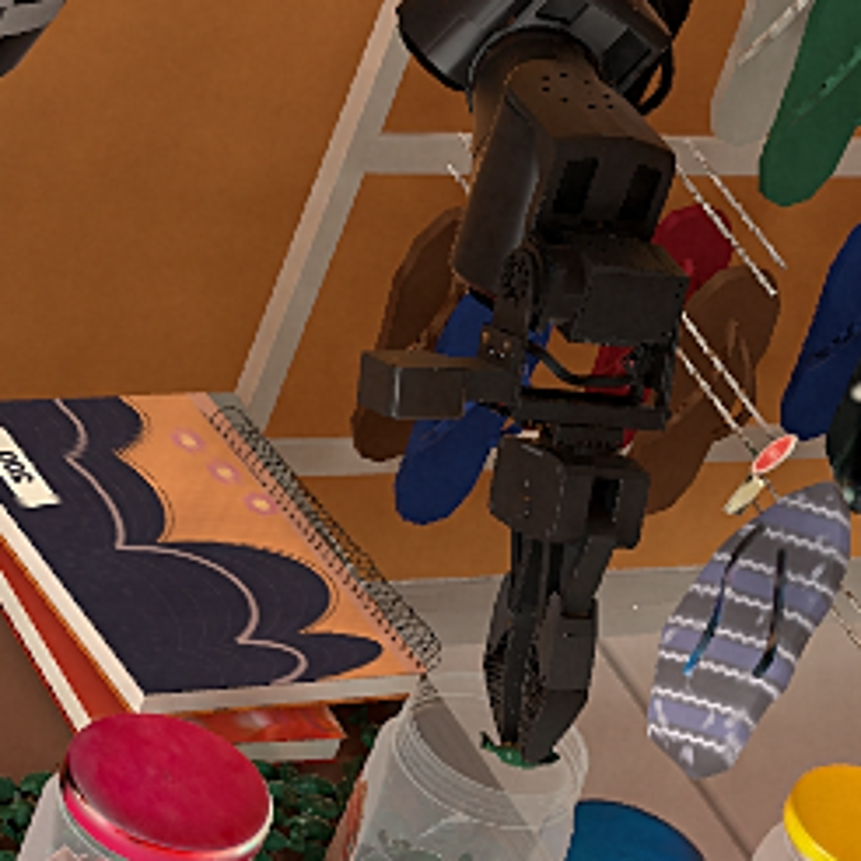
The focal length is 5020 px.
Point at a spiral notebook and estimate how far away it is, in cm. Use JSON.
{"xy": [201, 537], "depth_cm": 309.2}
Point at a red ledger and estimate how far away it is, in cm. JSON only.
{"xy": [54, 656], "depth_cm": 298.4}
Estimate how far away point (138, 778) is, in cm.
263.2
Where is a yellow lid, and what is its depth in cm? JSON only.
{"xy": [848, 834], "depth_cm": 323.5}
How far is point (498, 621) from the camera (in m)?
2.768
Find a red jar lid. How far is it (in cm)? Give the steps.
Position in the image: (120, 764)
Endpoints: (68, 745), (262, 842)
Span in the image = √((262 - 68)² + (842 - 745)²) = 217 px
True span ≈ 11.3 cm
Depth = focal length · true span / span in the image = 5020 · 11.3 / 217 = 261.4 cm
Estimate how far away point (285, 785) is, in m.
2.986
